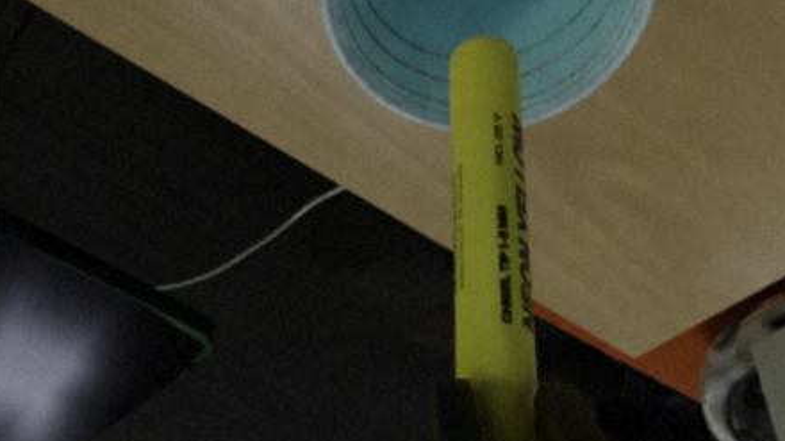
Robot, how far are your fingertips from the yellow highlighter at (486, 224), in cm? 4.5 centimeters
